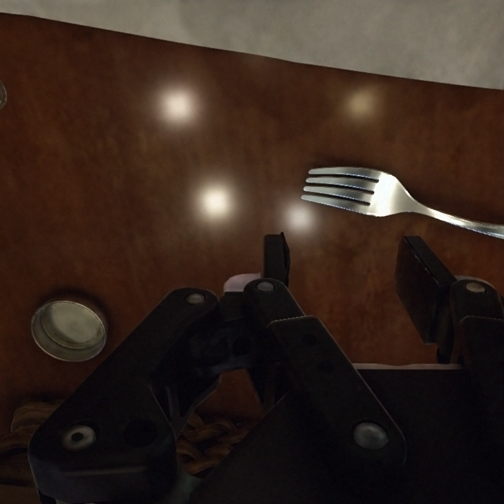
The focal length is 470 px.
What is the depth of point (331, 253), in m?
0.270
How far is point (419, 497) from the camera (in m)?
0.071
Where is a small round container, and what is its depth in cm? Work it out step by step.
Location: (84, 322)
Edge pixels: (30, 327), (108, 327)
Size in pixels = 108 - 30 = 78 px
Physical size ≈ 4.5 cm
Depth = focal length · physical size / size in pixels = 470 · 4.5 / 78 = 27.1 cm
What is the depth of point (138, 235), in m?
0.263
